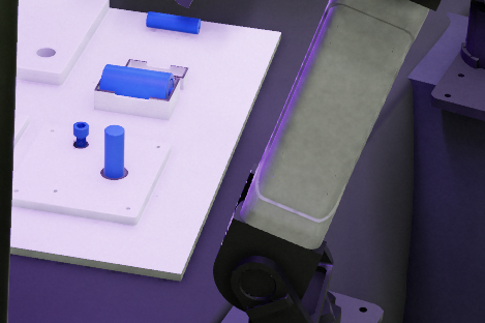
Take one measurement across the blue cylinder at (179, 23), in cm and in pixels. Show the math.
Physical size ≈ 5.1 cm
Edge pixels: (146, 19), (200, 26)
Size in the image = √((200 - 146)² + (26 - 19)²) = 54 px
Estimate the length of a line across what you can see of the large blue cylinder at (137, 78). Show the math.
Physical size ≈ 2.6 cm
Edge pixels: (134, 97), (139, 68)
Size in the image = √((139 - 134)² + (97 - 68)²) = 29 px
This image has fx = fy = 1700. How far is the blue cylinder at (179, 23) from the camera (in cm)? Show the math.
Distance = focal length · physical size / size in the image = 1700 · 5.1 / 54 = 160.6 cm
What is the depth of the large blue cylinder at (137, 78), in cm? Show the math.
Distance = focal length · physical size / size in the image = 1700 · 2.6 / 29 = 152.4 cm
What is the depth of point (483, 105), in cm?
151.4
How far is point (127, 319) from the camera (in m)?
1.221
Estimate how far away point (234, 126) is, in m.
1.446
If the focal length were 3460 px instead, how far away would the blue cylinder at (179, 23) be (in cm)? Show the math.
Distance = focal length · physical size / size in the image = 3460 · 5.1 / 54 = 326.8 cm
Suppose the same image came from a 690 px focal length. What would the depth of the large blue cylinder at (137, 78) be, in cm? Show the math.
Distance = focal length · physical size / size in the image = 690 · 2.6 / 29 = 61.9 cm
